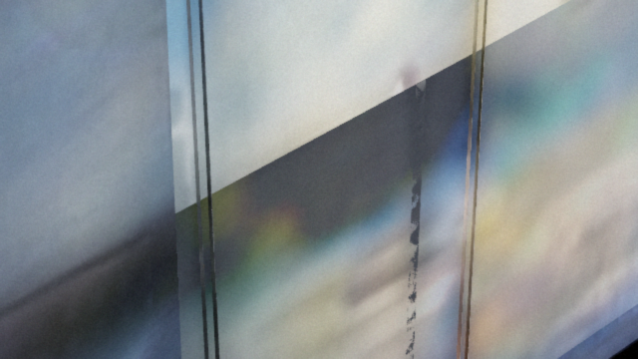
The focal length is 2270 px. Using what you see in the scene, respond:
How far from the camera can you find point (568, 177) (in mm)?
4206

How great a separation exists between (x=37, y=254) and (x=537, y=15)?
105.2 cm

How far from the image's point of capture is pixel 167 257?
3.506 metres

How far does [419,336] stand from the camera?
13.491ft

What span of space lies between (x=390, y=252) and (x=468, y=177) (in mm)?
194

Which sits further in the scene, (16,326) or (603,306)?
(603,306)

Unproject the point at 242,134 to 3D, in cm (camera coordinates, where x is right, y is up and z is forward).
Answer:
(-11.7, 7.0, 348.6)

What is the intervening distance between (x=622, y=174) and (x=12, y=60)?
1.619 m

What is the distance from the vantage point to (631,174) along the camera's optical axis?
4.365 meters

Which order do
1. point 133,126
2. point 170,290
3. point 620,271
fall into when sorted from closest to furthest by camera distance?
point 133,126 → point 170,290 → point 620,271

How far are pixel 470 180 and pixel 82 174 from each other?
92.9 centimetres

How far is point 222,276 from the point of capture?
3624 millimetres

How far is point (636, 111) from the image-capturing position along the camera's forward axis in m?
4.265

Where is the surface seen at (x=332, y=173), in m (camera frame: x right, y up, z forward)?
(0.022, 0.011, 3.693)

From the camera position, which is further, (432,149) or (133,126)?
(432,149)

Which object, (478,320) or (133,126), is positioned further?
(478,320)

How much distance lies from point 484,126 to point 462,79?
0.146m

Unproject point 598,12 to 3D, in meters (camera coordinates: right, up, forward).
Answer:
(0.493, 0.294, 4.010)

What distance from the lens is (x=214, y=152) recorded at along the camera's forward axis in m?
3.460

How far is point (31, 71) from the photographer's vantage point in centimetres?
310.6

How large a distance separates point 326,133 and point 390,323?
52.7cm

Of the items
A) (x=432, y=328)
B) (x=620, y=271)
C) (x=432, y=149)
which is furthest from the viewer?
(x=620, y=271)

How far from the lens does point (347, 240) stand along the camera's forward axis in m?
3.813
